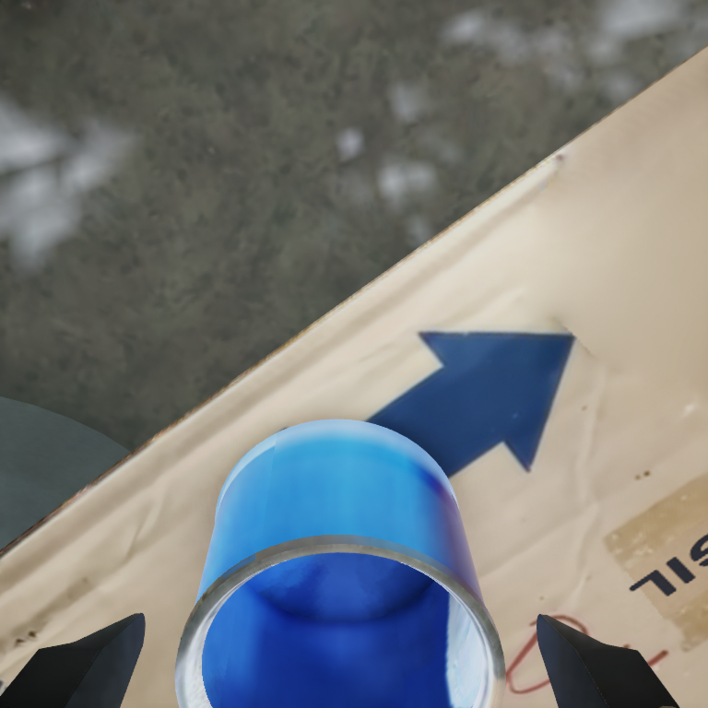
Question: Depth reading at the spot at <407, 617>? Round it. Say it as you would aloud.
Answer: twenty-four centimetres

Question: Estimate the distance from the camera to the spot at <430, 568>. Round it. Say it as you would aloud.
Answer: seventeen centimetres

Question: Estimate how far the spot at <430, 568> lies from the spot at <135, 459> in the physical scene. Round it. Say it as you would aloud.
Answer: ten centimetres

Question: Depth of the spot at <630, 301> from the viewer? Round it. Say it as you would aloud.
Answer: twenty-one centimetres

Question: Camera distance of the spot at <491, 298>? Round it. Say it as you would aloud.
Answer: twenty-one centimetres

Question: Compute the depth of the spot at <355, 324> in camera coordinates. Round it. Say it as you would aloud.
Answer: twenty-one centimetres

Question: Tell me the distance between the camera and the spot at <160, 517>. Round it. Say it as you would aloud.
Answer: twenty-three centimetres

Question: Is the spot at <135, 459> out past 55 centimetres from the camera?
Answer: no

